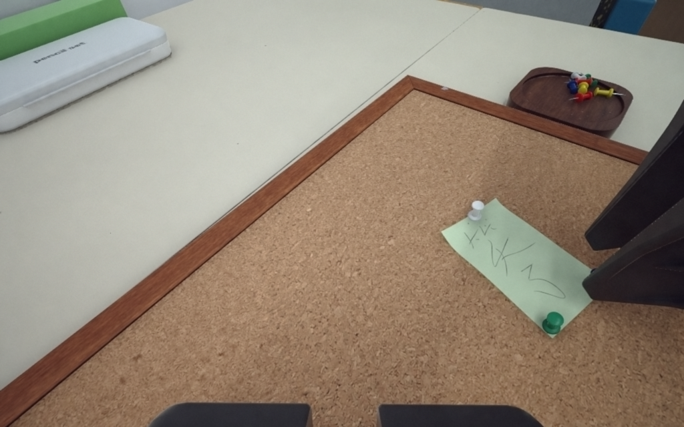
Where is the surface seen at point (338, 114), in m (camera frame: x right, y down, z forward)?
(-0.004, -0.094, 0.322)

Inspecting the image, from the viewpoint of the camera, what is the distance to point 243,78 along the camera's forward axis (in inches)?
14.70

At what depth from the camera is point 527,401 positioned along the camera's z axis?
5.84 inches

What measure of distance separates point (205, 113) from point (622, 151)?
35.3cm

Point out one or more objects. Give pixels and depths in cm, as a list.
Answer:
- green note [558, 277]: 18.6 cm
- white case [104, 44]: 36.9 cm

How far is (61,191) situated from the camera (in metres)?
0.264

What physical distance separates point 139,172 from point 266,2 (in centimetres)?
39.3

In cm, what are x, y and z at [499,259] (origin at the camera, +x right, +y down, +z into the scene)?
(9.0, 2.7, 19.4)

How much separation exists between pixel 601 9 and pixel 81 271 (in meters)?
1.191

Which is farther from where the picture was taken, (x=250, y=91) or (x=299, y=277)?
(x=250, y=91)

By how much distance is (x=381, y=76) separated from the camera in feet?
1.206

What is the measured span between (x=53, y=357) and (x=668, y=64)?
0.577 meters

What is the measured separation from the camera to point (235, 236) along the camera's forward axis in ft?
0.696

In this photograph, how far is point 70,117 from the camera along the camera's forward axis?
0.333 m

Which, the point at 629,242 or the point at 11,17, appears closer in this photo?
the point at 629,242

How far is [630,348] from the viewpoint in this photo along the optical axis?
16.1 centimetres

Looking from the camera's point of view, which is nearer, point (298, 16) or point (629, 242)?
point (629, 242)

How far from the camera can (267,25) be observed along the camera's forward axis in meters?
0.470
